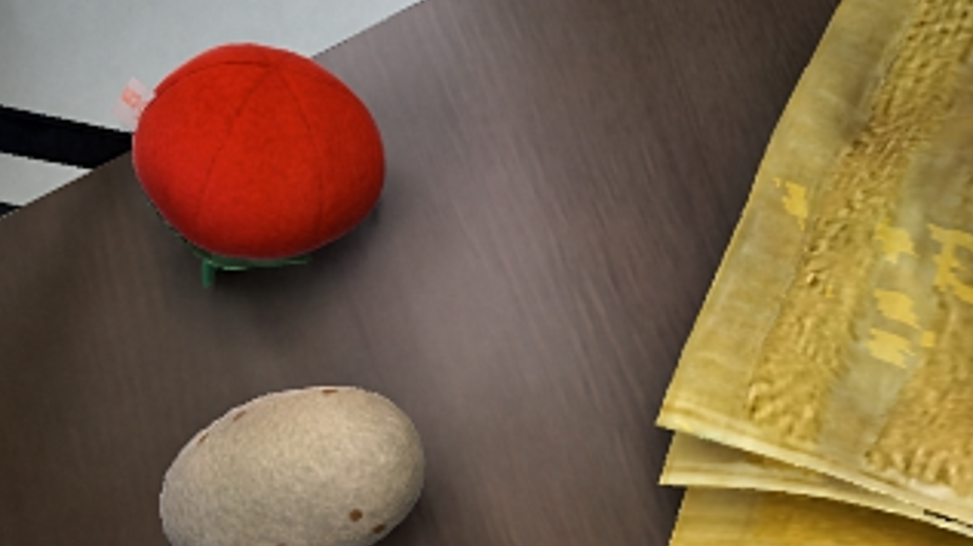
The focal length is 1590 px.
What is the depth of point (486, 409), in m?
0.361
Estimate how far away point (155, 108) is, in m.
0.359
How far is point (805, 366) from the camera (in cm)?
32.2
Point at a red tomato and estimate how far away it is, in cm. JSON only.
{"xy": [259, 179], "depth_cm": 35.4}
